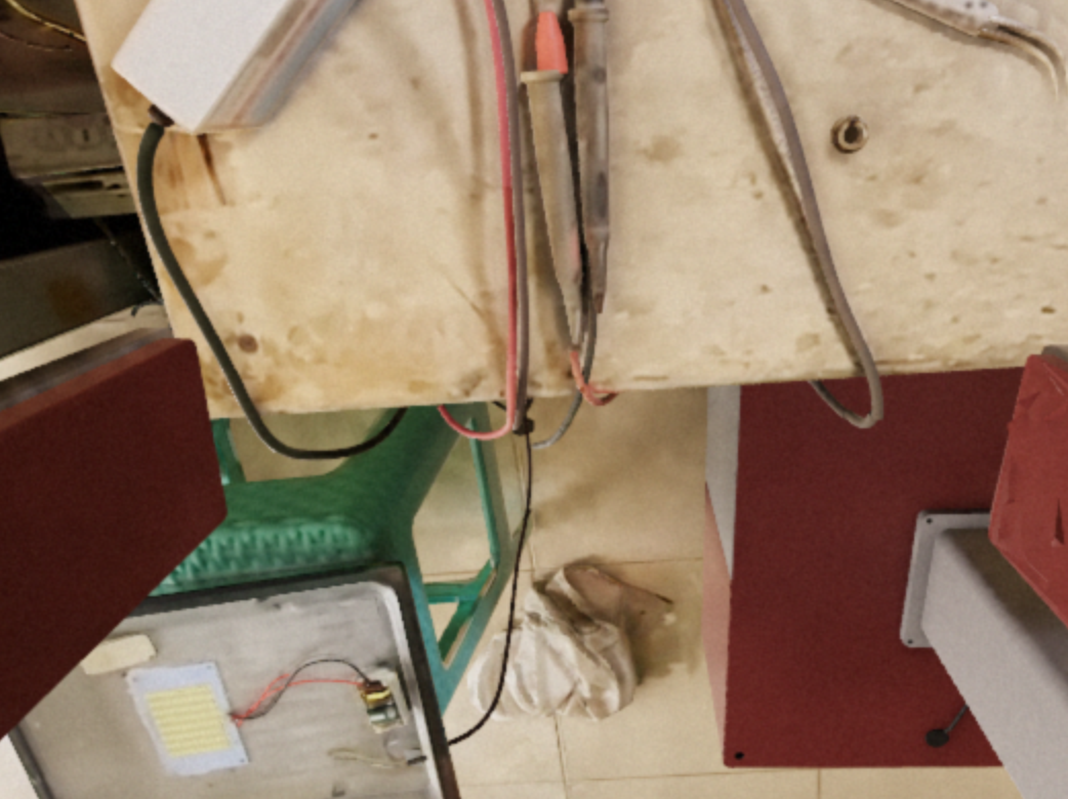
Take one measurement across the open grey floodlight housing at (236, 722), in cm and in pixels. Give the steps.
Actual size ~ 34.9 cm
Endpoints: (20, 761), (434, 687)
Apparent size = sqrt((434 - 20)**2 + (761 - 687)**2) = 421 px
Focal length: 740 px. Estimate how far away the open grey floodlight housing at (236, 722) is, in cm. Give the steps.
Depth = focal length * actual size / apparent size = 740 * 34.9 / 421 = 61.3 cm
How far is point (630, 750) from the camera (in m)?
1.351
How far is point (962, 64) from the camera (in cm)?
29.0
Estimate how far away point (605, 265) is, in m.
0.316
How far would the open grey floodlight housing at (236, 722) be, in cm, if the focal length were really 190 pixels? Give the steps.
Depth = focal length * actual size / apparent size = 190 * 34.9 / 421 = 15.8 cm
